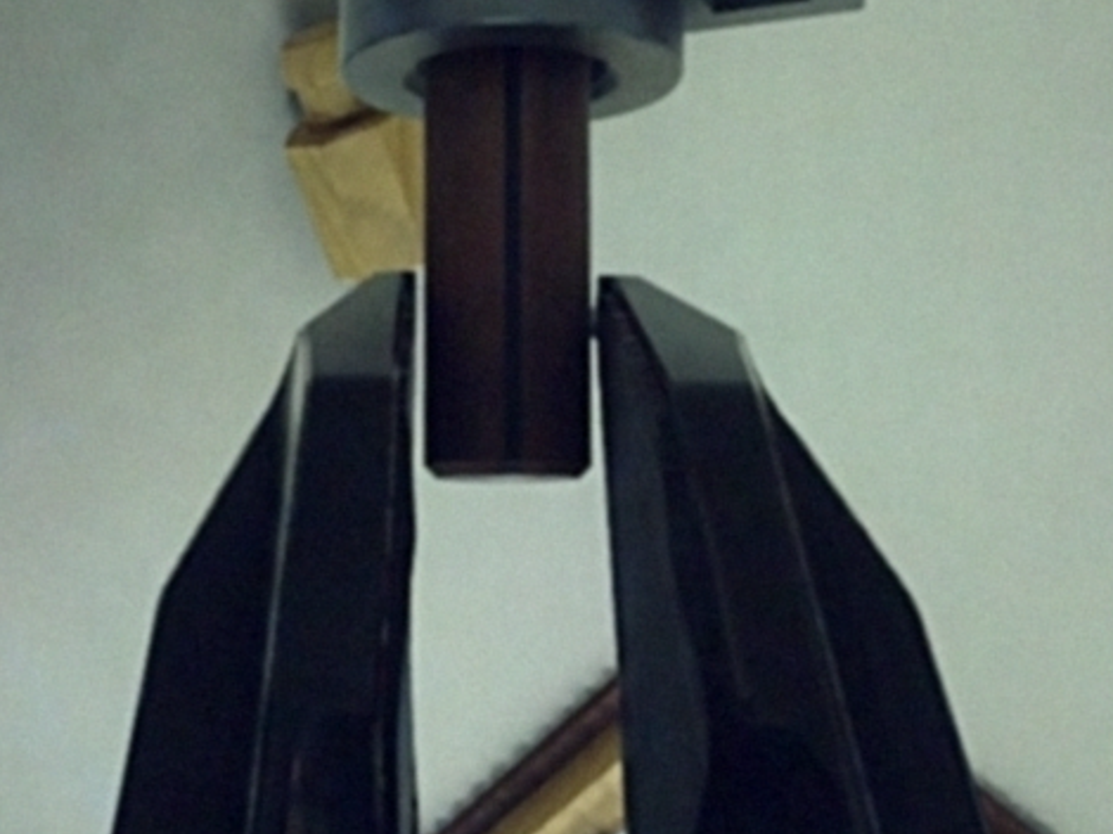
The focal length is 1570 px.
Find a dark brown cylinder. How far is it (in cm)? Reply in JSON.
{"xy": [472, 408], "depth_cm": 11.4}
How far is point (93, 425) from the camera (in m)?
0.27
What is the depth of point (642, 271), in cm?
25.0
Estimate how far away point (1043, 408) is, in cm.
25.9
